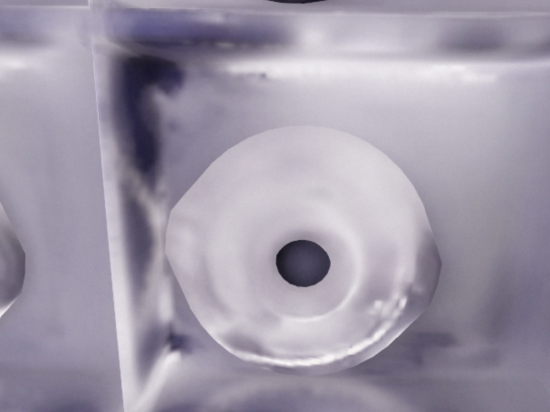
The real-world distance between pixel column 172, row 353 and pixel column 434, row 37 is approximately six centimetres.
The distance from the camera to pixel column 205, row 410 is nine centimetres.
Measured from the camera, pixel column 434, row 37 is eight centimetres away.
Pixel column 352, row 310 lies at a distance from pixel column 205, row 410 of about three centimetres.
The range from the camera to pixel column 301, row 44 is eight centimetres.
